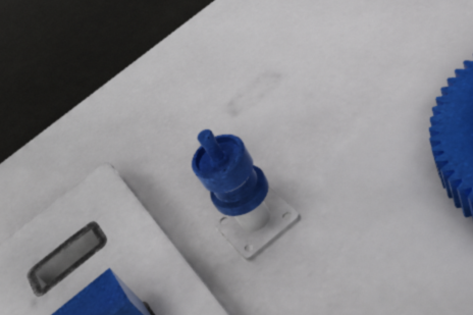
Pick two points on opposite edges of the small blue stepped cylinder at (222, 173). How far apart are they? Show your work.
True size ≈ 1.3 cm
Edge pixels: (203, 186), (250, 155)
Size in pixels = √((250 − 203)² + (186 − 155)²) = 56 px
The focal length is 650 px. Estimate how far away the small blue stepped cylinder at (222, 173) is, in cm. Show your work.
Distance from the camera = focal length × true size ÷ size in pixels = 650 × 1.3 ÷ 56 = 15.1 cm
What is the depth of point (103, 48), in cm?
27.7
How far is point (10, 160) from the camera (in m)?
0.238
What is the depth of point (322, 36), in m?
0.207
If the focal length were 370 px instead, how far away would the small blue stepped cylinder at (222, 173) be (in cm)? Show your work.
Distance from the camera = focal length × true size ÷ size in pixels = 370 × 1.3 ÷ 56 = 8.6 cm
